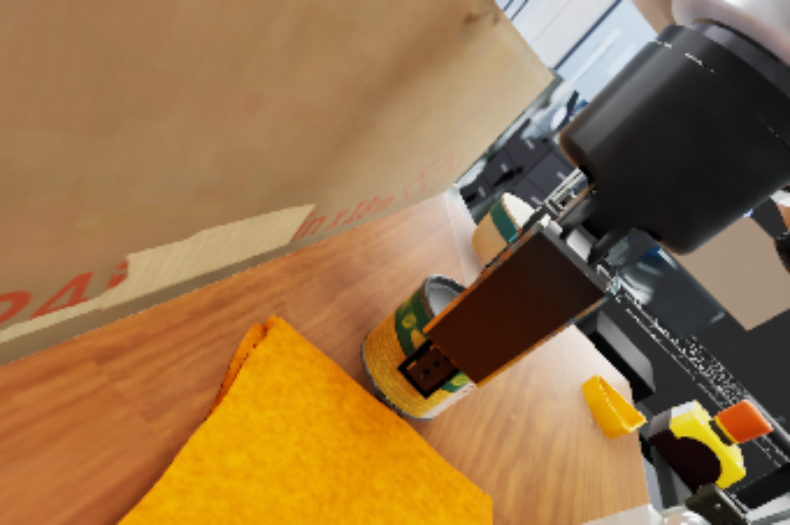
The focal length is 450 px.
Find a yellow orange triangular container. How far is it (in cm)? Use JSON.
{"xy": [605, 412], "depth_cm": 41.0}
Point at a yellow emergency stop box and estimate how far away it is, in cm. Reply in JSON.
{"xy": [700, 447], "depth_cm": 49.2}
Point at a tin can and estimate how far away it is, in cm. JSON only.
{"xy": [389, 337], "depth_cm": 24.1}
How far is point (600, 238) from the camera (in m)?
0.170
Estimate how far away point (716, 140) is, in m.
0.146
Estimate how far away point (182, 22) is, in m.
0.105
